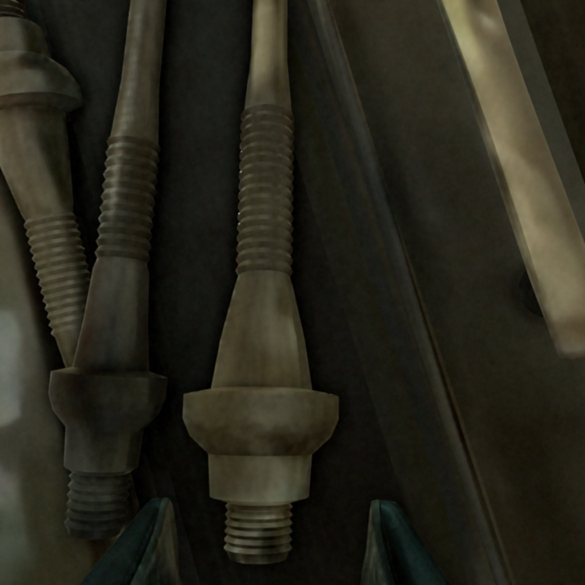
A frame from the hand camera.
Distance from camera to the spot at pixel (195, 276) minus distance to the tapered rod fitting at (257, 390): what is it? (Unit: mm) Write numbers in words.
twenty-nine millimetres
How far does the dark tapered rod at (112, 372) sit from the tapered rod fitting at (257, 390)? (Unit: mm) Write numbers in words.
twenty-nine millimetres
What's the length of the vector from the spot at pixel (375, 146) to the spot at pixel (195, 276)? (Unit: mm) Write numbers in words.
forty-nine millimetres
